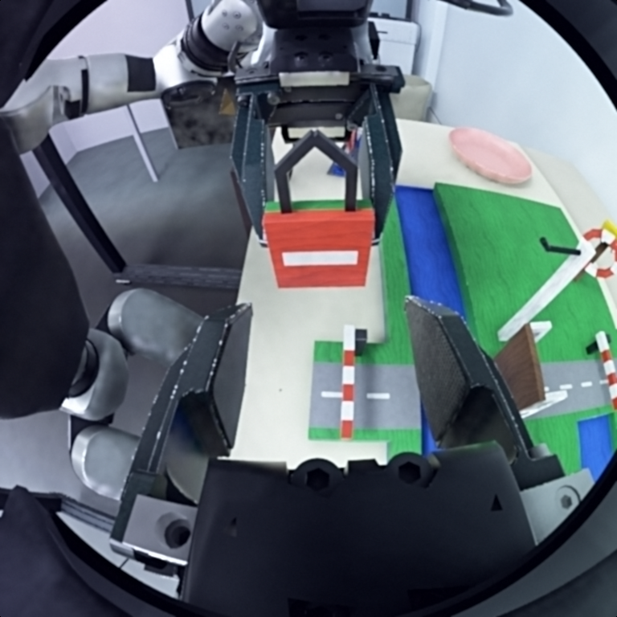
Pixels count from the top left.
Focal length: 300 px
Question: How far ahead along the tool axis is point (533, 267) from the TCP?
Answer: About 20.3 centimetres.

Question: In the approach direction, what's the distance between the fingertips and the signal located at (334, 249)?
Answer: 1.1 centimetres from the fingertips.

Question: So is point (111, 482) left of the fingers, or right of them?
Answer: I'm going with left.

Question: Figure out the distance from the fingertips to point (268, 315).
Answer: The fingertips are 22.6 centimetres from point (268, 315).

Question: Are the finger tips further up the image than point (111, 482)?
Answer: Yes.

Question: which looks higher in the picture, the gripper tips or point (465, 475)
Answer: The gripper tips are higher in the picture.

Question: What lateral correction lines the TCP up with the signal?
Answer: 0.2 centimetres to the right.

